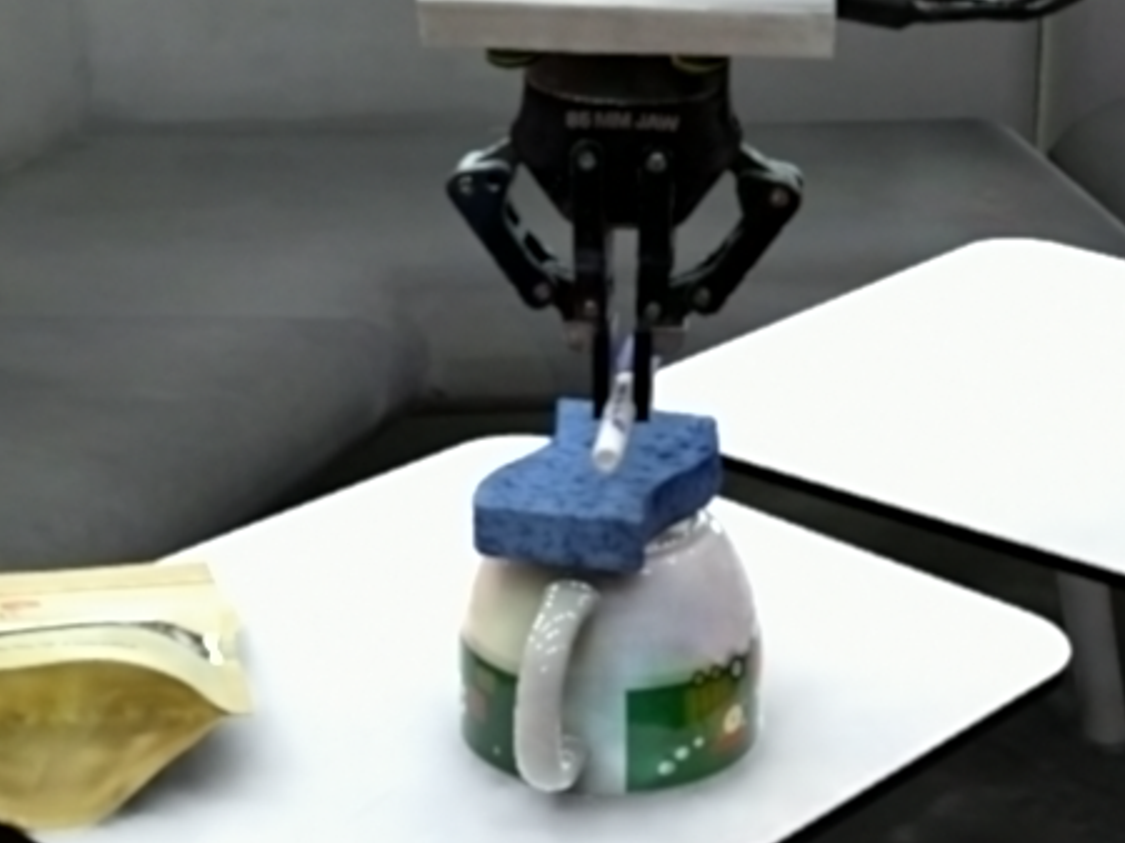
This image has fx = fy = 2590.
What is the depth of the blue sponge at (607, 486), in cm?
102.2
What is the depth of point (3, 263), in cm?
214.8
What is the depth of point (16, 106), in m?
2.444
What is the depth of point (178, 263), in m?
2.148
